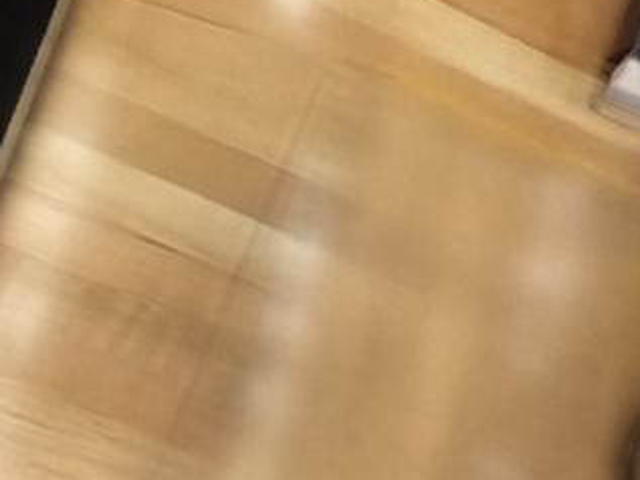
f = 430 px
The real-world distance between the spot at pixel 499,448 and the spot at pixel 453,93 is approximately 0.168 m.
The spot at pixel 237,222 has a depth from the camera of 0.190 m.
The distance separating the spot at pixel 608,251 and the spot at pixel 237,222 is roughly 0.179 m.
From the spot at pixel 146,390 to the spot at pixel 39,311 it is 0.057 m.
